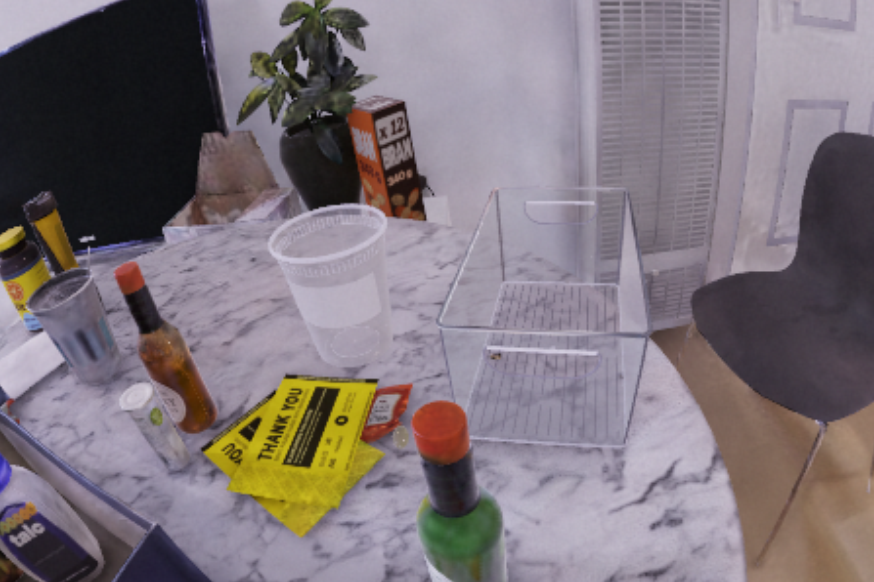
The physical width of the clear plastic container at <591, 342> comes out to 15.7 cm.
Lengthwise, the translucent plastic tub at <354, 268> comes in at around 16.4 cm.
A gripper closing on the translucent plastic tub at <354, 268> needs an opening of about 9.7 cm.
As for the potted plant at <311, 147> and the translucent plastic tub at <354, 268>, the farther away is the potted plant.
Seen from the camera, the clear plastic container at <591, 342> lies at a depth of 33.6 cm.
